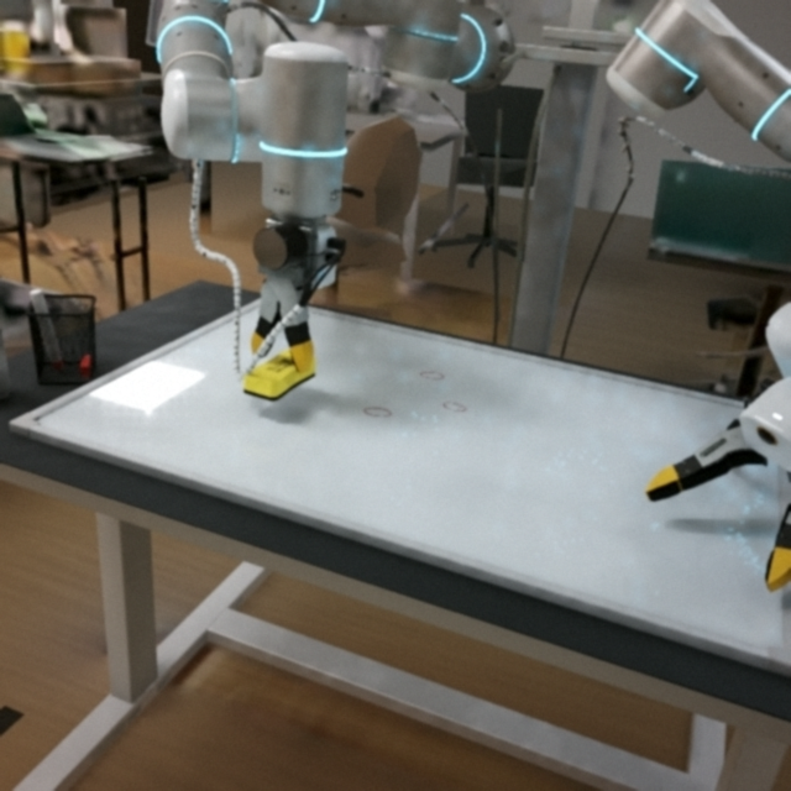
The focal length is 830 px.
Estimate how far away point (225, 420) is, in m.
1.060
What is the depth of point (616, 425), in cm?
114.3
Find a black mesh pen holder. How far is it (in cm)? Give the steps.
Location: (69, 370)
Edge pixels: (60, 294), (61, 385)
Apparent span = sqrt((61 - 60)^2 + (385 - 294)^2) = 91 px
True span ≈ 13.1 cm
Distance from the camera = focal length * true span / apparent span = 830 * 13.1 / 91 = 119.5 cm
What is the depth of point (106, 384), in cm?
112.7
